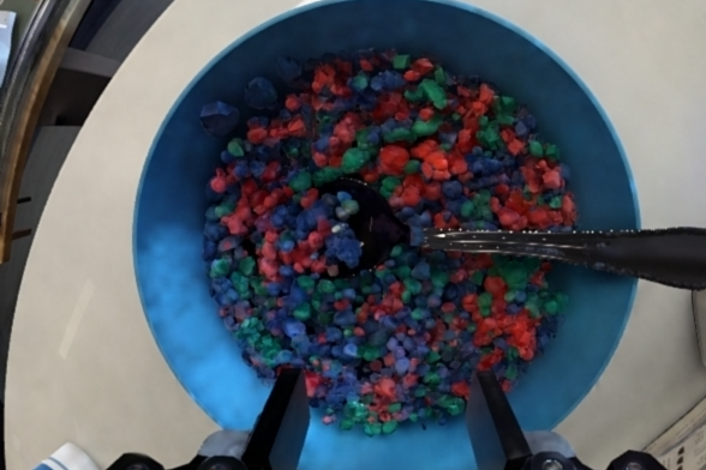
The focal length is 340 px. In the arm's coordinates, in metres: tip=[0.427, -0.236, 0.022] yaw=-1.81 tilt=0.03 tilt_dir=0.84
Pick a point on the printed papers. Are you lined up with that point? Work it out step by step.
Printed papers: at (692, 456)
Where the gripper would land: (388, 334)
Error right in the picture ≈ 0.295 m
Error up in the picture ≈ -0.167 m
Picture right, in the arm's axes = (cos(yaw), sin(yaw)) = (cos(-1.81), sin(-1.81)) = (-0.237, -0.972)
Picture up, in the arm's axes = (-sin(yaw), cos(yaw)) = (0.972, -0.237)
Move = error right · picture right + error up · picture up = 0.295 · (-0.237, -0.972) + (-0.167) · (0.972, -0.237) = (-0.232, -0.247) m
New position = tip + move = (0.427, -0.236) + (-0.232, -0.247) = (0.195, -0.483) m
Length of the move = √((-0.232)² + (-0.247)²) = 0.339 m
Lined up (within 0.02 m)? 0.339 ≥ 0.02, so no
